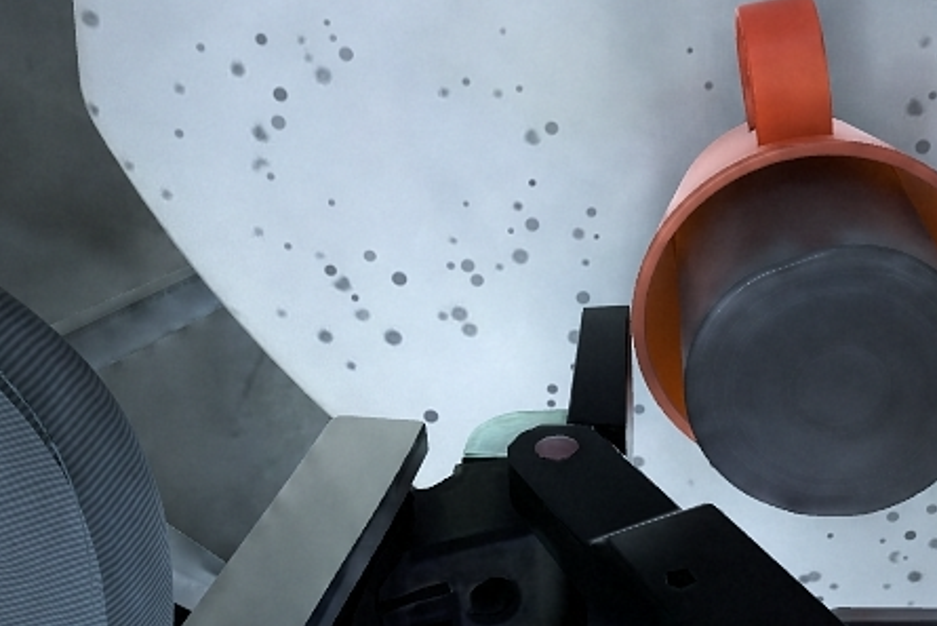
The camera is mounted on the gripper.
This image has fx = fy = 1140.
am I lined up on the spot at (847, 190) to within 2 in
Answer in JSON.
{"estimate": true}
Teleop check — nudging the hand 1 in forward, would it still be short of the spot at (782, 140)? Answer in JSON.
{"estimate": false}
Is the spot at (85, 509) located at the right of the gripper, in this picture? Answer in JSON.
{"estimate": false}
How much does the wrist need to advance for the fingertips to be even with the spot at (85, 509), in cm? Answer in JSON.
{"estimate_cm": 17}
